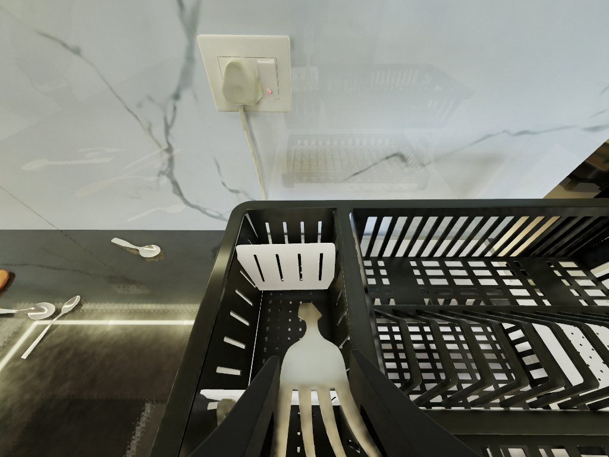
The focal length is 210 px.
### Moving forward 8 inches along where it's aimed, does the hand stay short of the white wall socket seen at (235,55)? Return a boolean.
True

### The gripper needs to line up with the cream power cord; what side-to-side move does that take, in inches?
Left: 4 inches.

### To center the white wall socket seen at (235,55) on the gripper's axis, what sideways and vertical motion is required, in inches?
Left: 4 inches, then up: 9 inches.

